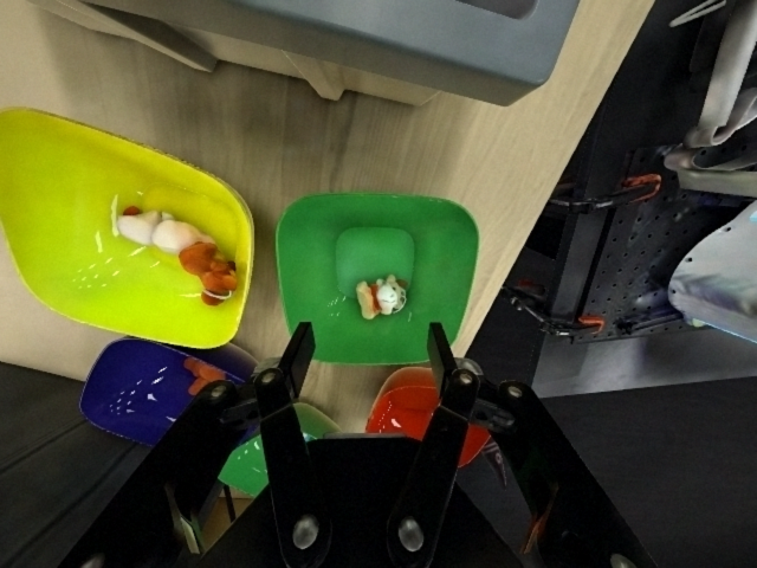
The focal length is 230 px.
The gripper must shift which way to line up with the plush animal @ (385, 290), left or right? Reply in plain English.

Pretty sure it's right.

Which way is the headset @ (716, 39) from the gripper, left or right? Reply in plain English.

Right, no doubt.

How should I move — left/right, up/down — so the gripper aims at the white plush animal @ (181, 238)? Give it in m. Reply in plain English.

The move is 0.208 m to the left and 0.022 m up.

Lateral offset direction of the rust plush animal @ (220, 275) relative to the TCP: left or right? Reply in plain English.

Left.

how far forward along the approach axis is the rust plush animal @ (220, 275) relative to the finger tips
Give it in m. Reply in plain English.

About 0.109 m.

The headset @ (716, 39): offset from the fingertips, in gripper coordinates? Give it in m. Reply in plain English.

Measured from the fingertips in the end effector's frame, the headset @ (716, 39) lies 0.324 m to the right, 0.198 m up and 0.179 m forward.

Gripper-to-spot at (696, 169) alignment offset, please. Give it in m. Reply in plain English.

Roughly 0.349 m to the right and 0.088 m up.

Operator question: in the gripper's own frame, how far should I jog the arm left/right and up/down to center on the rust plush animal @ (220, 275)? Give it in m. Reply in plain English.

The alignment correction needed for the rust plush animal @ (220, 275) in the end effector's frame is 0.171 m to the left and 0.015 m down.

